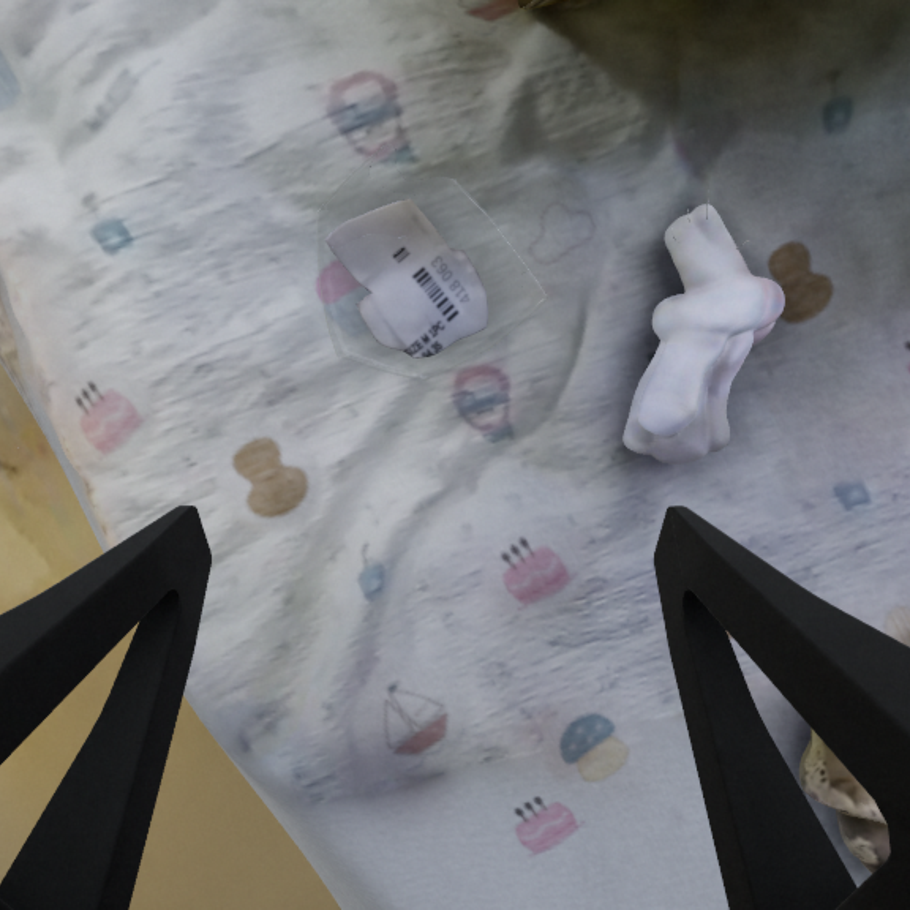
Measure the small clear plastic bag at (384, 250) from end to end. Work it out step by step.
True size ≈ 6.6 cm
Opposite edges: (335, 190), (472, 357)
Size in pixels = √((472 - 335)² + (357 - 190)²) = 216 px
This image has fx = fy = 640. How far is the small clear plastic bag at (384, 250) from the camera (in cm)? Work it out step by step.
Distance = focal length × true size / size in pixels = 640 × 6.6 / 216 = 19.6 cm
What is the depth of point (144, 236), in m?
0.19
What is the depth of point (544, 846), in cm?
22.8
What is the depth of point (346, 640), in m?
0.21
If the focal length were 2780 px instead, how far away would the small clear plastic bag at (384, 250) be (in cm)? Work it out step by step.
Distance = focal length × true size / size in pixels = 2780 × 6.6 / 216 = 84.9 cm
